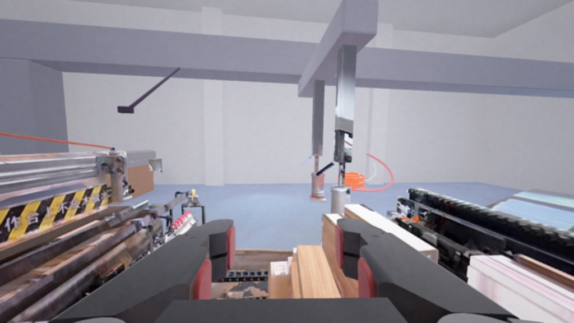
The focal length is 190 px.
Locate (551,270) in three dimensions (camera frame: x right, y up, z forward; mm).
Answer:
(567, -232, 410)

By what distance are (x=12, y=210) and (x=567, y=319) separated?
1.143 meters

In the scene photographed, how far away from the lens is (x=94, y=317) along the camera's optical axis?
0.214 ft

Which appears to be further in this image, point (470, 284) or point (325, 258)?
point (470, 284)

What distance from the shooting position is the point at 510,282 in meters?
0.398

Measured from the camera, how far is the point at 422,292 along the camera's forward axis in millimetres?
77

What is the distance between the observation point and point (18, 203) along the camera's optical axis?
466 millimetres

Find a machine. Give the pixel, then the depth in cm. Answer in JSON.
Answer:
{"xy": [92, 228], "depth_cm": 64.8}

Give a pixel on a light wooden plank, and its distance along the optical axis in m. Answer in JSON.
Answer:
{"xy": [313, 264], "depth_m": 0.275}

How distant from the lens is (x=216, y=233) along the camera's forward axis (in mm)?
158

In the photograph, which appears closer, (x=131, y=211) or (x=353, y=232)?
(x=353, y=232)

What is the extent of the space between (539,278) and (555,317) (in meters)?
0.086

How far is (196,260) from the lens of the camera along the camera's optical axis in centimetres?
10.7

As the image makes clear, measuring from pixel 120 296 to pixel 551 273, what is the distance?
73.6cm

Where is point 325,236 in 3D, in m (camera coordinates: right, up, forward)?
(0.076, -0.149, 0.377)

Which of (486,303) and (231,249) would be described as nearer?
(486,303)

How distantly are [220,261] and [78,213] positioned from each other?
771mm

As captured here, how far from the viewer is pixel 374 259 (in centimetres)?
10.6

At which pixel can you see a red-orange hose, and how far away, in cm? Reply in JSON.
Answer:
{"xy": [50, 140], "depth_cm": 56.7}

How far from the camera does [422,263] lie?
0.100 m
